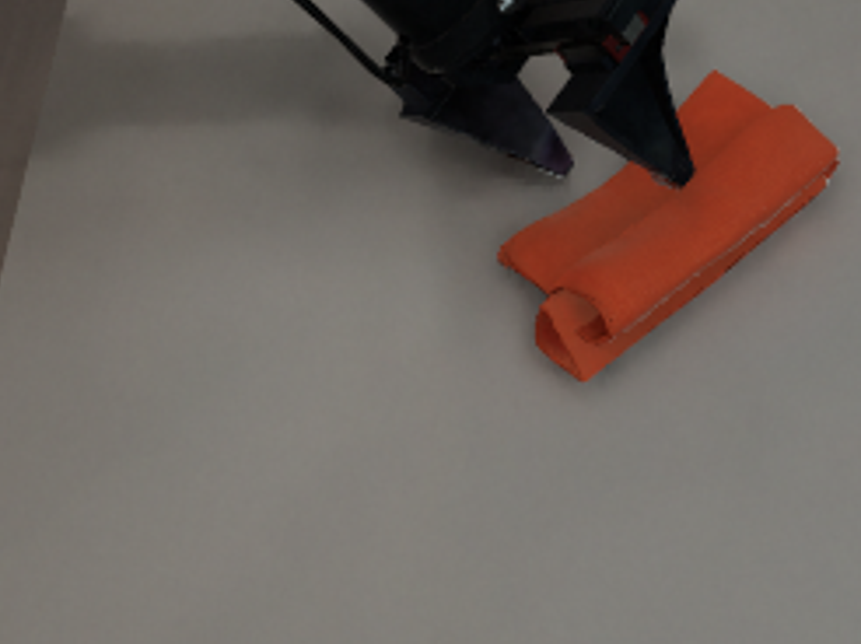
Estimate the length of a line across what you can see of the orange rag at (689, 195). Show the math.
Real size ≈ 16.2 cm
Endpoints: (535, 323), (797, 107)
Size in the image = √((797 − 535)² + (323 − 107)²) = 340 px
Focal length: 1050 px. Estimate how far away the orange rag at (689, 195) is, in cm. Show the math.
Depth = focal length × real size / size in the image = 1050 × 16.2 / 340 = 50.0 cm
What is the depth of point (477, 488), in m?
0.430
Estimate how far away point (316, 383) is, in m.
0.466
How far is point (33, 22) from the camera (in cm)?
183.1
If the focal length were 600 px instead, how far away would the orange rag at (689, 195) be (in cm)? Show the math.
Depth = focal length × real size / size in the image = 600 × 16.2 / 340 = 28.6 cm
